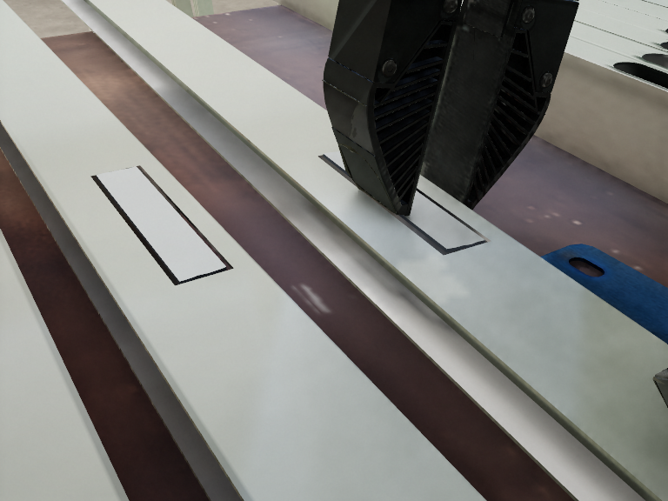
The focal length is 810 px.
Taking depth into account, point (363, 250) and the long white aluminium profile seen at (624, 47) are 15.5 centimetres apart.
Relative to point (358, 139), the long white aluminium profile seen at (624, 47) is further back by 9.7 centimetres.
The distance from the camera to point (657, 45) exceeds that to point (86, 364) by 12.0 centimetres.
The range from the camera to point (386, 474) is 16.0 centimetres.
